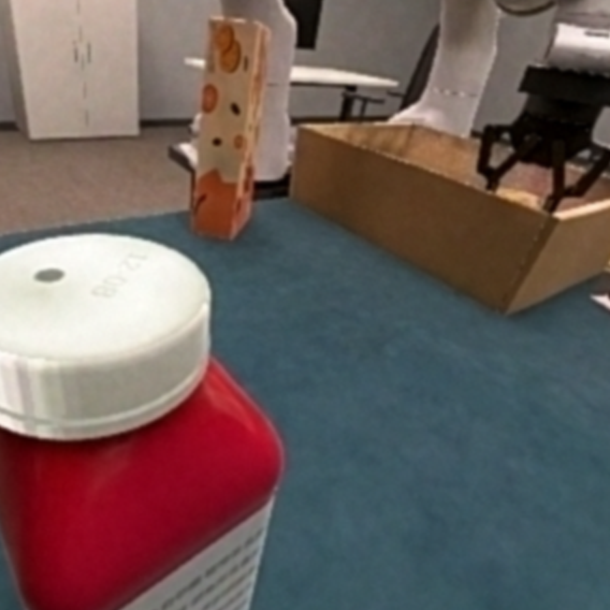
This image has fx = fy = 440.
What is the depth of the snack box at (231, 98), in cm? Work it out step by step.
Actual span ≈ 22.4 cm
Edge pixels: (216, 235), (240, 19)
Span in the image = √((240 − 216)² + (235 − 19)²) = 217 px
Distance = focal length × actual span ÷ span in the image = 440 × 22.4 ÷ 217 = 45.4 cm
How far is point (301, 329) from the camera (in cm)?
38.7
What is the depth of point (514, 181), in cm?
63.4
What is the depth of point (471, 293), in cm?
46.7
